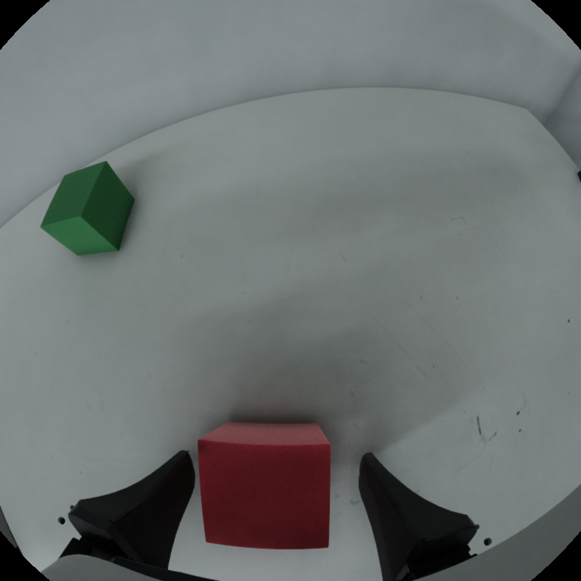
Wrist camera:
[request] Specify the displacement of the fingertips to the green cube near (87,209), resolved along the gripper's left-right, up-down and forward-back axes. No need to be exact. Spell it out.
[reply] left twelve centimetres, up fourteen centimetres, forward three centimetres
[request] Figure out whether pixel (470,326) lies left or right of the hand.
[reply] right
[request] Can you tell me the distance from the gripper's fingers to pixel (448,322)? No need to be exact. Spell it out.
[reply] fourteen centimetres
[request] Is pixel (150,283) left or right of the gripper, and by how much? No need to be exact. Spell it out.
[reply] left nine centimetres
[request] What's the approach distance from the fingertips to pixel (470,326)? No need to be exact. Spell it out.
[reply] four centimetres
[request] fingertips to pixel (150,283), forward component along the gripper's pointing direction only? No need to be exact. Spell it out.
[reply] six centimetres
